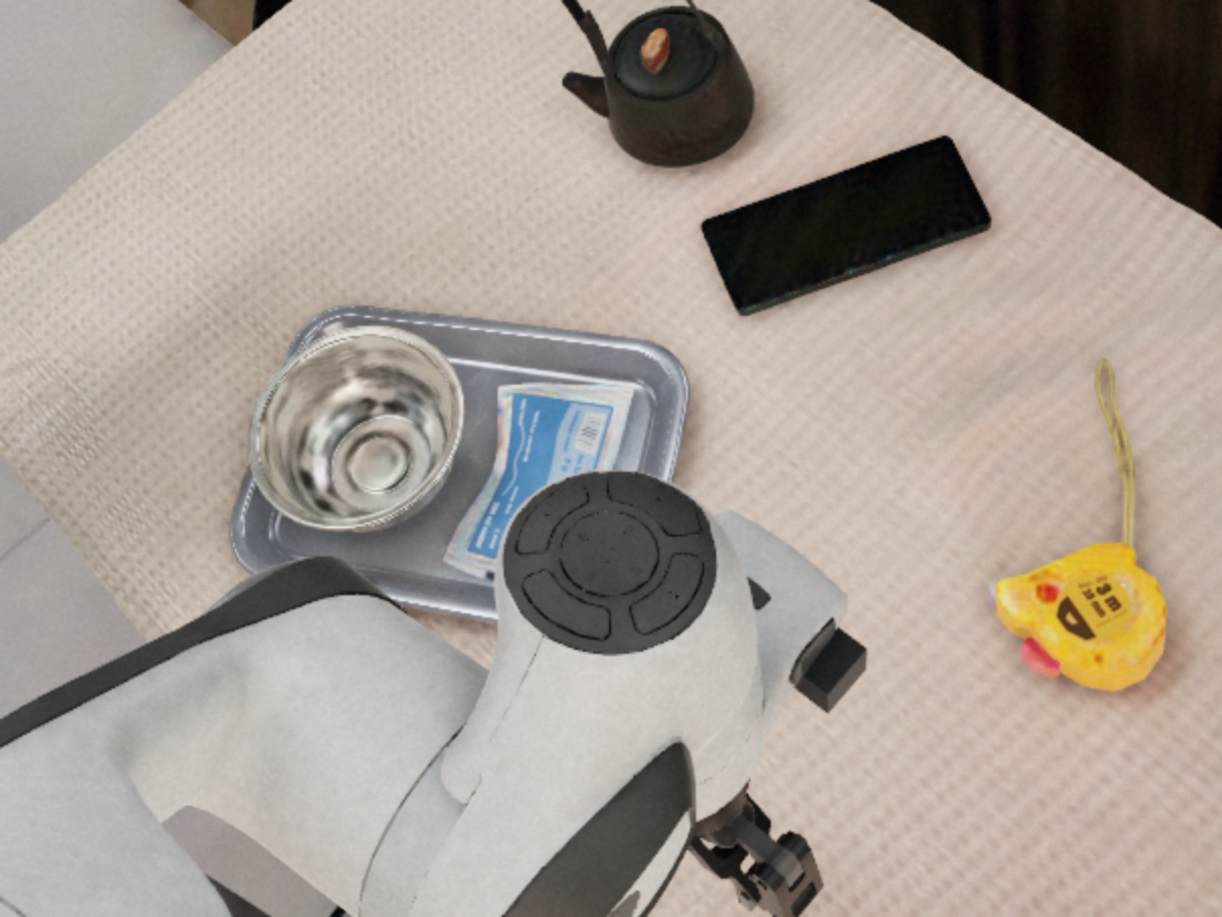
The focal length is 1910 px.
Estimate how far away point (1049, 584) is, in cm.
99.3
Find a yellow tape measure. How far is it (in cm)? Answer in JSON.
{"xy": [1091, 606], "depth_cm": 98.1}
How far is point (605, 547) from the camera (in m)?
0.616
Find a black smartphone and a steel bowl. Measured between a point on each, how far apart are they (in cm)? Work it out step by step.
Black smartphone: pixel (753, 241), depth ~ 116.8 cm
Steel bowl: pixel (383, 442), depth ~ 118.2 cm
Difference in the image plane ~ 25.8 cm
Depth difference = 118.2 - 116.8 = 1.4 cm
Total distance = sqrt(difference in the image plane**2 + depth difference**2) = sqrt(25.8**2 + 1.4**2) = 25.8 cm
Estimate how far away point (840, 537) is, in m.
1.071
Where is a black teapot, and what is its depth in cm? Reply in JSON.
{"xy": [682, 130], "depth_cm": 118.3}
